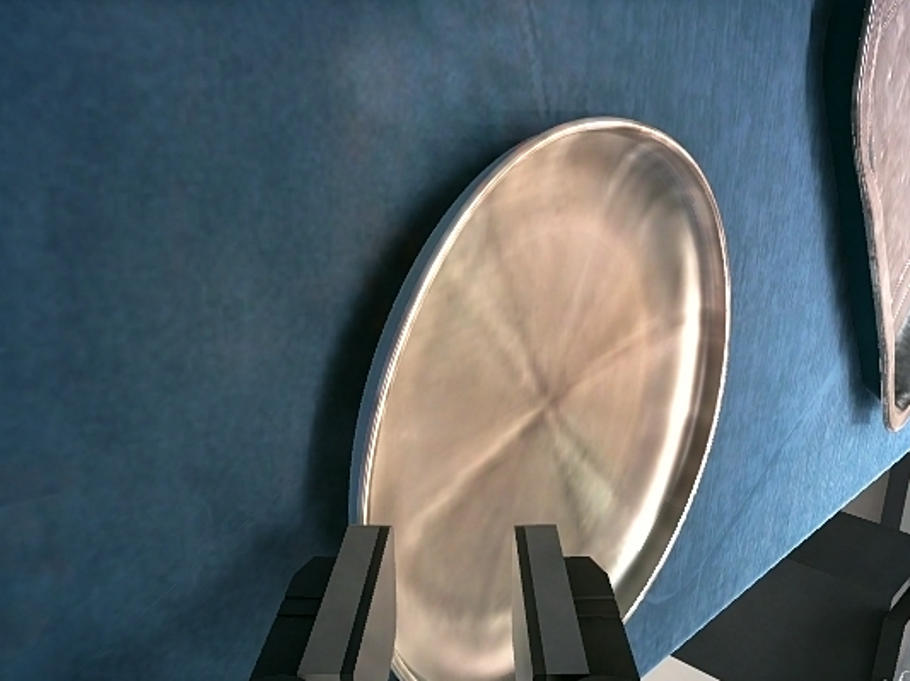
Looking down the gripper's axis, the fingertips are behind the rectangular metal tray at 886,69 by 9.5 inches.
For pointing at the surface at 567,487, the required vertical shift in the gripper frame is down.
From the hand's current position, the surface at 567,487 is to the right.
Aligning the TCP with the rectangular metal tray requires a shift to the right.
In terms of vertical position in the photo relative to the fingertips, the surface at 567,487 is further up.
